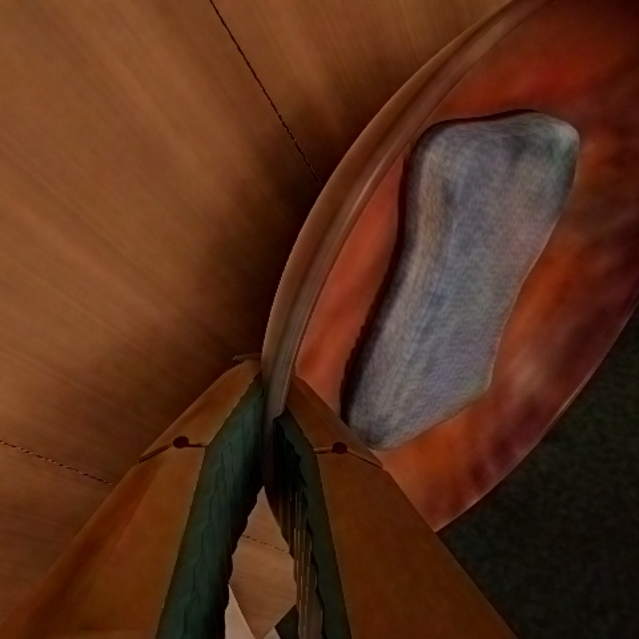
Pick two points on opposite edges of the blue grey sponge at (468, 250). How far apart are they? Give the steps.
Actual size ≈ 12.3 cm
Opposite edges: (416, 436), (508, 110)
Size in pixels = sqrt((508 - 416)^2 + (436 - 110)^2) = 339 px
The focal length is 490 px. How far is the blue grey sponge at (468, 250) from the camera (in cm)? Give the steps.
Depth = focal length * actual size / size in pixels = 490 * 12.3 / 339 = 17.8 cm
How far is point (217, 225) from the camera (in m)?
0.176
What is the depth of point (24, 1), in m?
0.118
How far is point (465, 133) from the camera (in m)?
0.142
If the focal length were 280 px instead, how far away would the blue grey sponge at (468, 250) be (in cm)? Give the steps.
Depth = focal length * actual size / size in pixels = 280 * 12.3 / 339 = 10.2 cm
